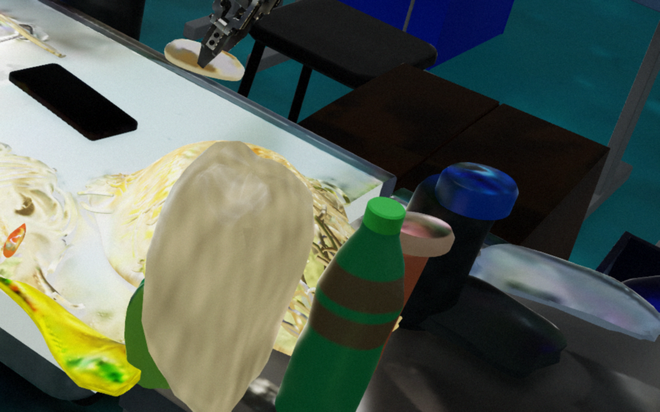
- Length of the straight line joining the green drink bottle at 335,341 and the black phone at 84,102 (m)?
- 0.54 meters.
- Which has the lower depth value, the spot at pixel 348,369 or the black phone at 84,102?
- The spot at pixel 348,369.
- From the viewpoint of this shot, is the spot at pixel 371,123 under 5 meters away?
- Yep.
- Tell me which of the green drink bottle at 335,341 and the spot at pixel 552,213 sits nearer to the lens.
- The green drink bottle at 335,341.
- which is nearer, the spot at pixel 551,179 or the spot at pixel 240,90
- The spot at pixel 551,179.
